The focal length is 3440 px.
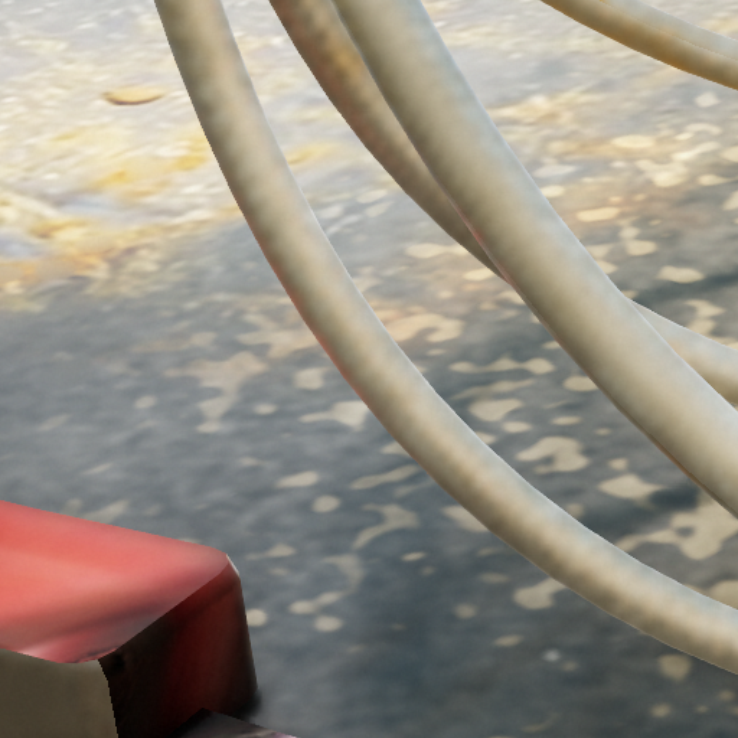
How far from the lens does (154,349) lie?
1.372 feet

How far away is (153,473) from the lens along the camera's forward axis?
38.9cm

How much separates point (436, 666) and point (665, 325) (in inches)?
1.81

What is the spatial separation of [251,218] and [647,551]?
78 mm

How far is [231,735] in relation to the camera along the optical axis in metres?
0.33

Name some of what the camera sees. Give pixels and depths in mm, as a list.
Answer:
- large wire whisk (437, 159): 239 mm

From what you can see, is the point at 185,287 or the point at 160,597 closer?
the point at 160,597

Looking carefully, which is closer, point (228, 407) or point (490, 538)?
point (490, 538)

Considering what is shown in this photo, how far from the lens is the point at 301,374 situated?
40.7 cm

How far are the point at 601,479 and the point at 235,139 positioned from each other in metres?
0.09

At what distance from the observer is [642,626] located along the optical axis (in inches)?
12.39

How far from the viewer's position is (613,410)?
15.32 inches

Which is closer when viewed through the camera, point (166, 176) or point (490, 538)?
point (490, 538)

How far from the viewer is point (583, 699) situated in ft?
1.10

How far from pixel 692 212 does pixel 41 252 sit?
8.5cm

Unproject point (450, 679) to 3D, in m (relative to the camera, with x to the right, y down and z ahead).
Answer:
(0.008, 0.031, 0.342)

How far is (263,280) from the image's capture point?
1.418ft

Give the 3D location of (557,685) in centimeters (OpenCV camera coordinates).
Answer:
(1.9, 3.1, 33.9)
